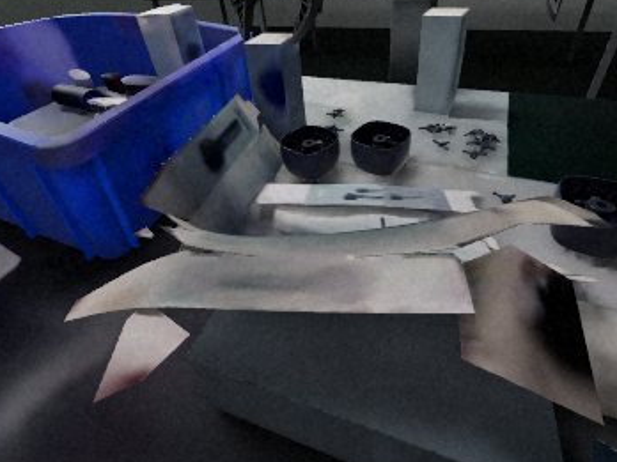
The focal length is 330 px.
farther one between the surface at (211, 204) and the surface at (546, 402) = surface at (211, 204)
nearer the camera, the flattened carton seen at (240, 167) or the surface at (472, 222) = surface at (472, 222)
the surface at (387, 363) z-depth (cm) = 23
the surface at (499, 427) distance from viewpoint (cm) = 20
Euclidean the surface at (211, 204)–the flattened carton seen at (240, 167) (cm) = 8
